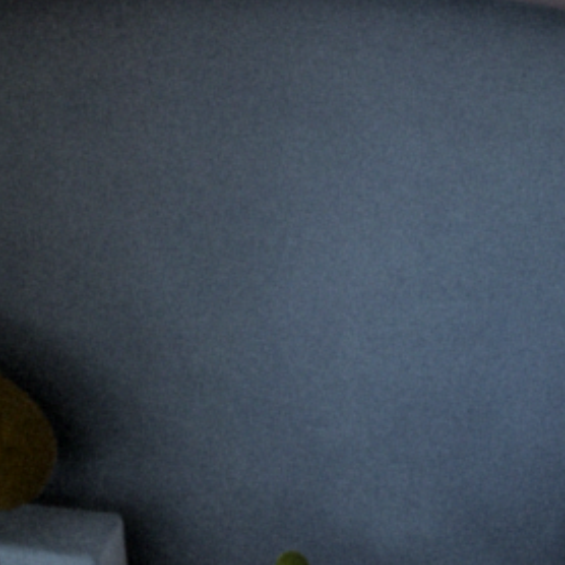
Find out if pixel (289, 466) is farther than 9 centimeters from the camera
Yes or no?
yes
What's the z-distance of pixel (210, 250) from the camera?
0.124 meters
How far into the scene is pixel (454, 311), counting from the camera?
0.122 meters
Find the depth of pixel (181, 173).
0.122 meters
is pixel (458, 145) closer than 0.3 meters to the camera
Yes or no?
yes
